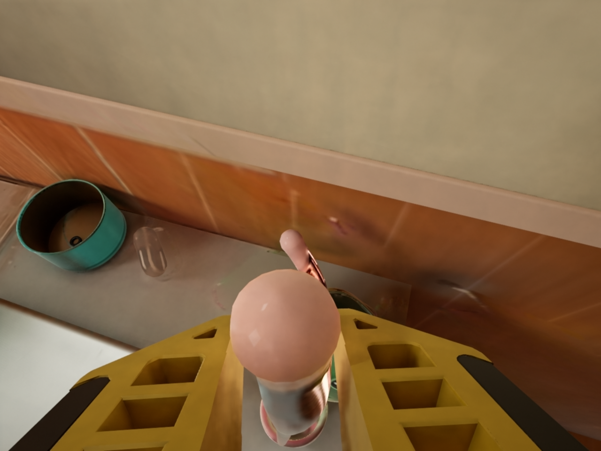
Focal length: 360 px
Q1. which is deeper point [17, 370] or the teal tin can at [48, 234]
(A) point [17, 370]
(B) the teal tin can at [48, 234]
A1. (B) the teal tin can at [48, 234]

Q2. In this image, is point [281, 240] over 30 cm away from the camera?
(A) No
(B) Yes
A2. (A) No

Q3. Report the depth difference of point [340, 299] with respect to point [325, 383].
(A) 20 cm
(B) 35 cm
A3. (A) 20 cm

Q4. closer one? point [73, 259] / the makeup brush at [305, 316]
(A) point [73, 259]
(B) the makeup brush at [305, 316]
A4. (B) the makeup brush at [305, 316]

Q5. Identify whichever of point [297, 402] and point [68, 387] lies farther from the camera.
(A) point [68, 387]
(B) point [297, 402]
A5. (A) point [68, 387]

